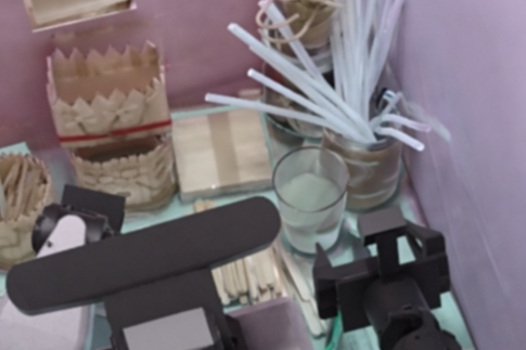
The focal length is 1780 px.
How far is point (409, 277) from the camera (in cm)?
173.6
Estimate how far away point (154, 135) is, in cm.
203.3
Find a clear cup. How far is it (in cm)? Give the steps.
Pixel: (309, 204)
Opposite edges: (278, 207), (346, 190)
Size in pixels = √((346 − 278)² + (207 − 190)²) = 70 px
Real size ≈ 7.9 cm
Depth = focal length × real size ÷ size in pixels = 1780 × 7.9 ÷ 70 = 200.9 cm
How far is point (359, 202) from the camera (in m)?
1.99
